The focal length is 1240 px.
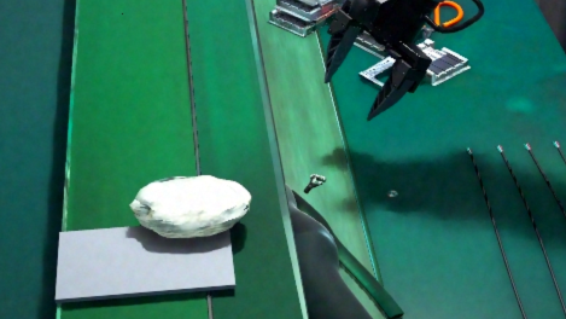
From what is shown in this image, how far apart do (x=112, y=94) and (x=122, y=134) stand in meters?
0.092

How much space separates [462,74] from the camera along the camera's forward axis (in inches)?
68.89

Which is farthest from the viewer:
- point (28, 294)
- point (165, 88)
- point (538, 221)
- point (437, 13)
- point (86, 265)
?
point (437, 13)

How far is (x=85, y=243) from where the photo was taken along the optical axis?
1.305 m

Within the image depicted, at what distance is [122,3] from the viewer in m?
1.759

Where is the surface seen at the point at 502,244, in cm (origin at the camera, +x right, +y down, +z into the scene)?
(25.6, 9.9, 144.3)

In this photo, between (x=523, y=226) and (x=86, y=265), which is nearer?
(x=86, y=265)

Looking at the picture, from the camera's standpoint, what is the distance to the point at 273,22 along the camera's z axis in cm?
188.0

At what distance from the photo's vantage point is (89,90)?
1572mm

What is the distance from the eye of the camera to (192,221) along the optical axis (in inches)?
50.62

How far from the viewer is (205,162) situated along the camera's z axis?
1.438 m

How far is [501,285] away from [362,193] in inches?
8.92

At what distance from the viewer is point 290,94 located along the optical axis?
1.717m

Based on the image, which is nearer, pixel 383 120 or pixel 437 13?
pixel 383 120

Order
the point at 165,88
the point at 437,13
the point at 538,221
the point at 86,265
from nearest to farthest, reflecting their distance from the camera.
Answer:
the point at 86,265
the point at 538,221
the point at 165,88
the point at 437,13

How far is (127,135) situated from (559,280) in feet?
1.746

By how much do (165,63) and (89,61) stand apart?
4.00 inches

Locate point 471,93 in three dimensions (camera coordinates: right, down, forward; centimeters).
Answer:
(26.0, -9.1, 170.8)

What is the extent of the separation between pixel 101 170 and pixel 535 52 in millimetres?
702

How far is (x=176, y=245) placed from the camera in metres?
1.299

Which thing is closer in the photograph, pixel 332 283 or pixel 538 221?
pixel 332 283

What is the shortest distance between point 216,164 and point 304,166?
0.179 meters

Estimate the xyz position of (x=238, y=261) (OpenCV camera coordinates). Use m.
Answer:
(-0.047, 0.107, 1.293)
